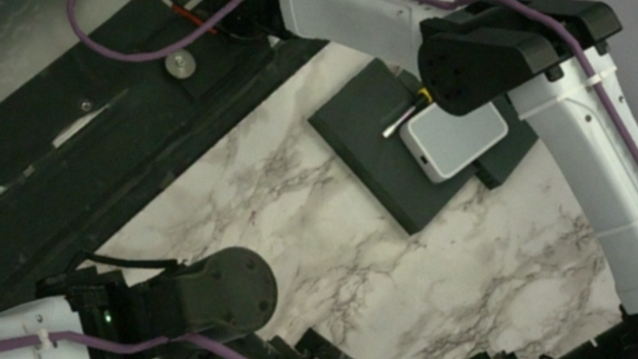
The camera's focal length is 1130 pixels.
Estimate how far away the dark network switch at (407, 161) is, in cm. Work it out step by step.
Actual size ≈ 15.8 cm
Endpoints: (341, 87), (445, 204)
Size in the image = sqrt((445 - 341)^2 + (204 - 87)^2) = 157 px
Distance from the camera = focal length * actual size / size in the image = 1130 * 15.8 / 157 = 113.7 cm
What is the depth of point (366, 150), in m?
1.125
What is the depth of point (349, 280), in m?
1.105
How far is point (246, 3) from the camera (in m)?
1.031
